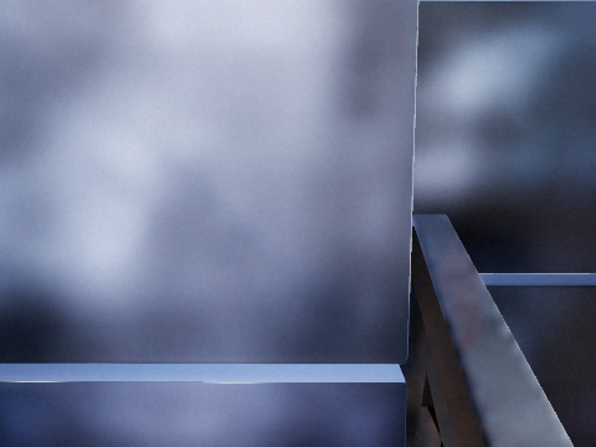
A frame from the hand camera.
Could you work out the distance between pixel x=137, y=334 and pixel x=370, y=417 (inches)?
0.9 in
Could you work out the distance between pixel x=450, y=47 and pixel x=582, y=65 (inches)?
0.7 in
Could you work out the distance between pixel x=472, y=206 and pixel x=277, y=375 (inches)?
1.6 in
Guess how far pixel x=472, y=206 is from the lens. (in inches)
3.5 in
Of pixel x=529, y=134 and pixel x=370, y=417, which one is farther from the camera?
pixel x=529, y=134
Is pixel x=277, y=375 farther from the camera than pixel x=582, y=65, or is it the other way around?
pixel x=582, y=65
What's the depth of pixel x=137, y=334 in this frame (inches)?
2.4 in
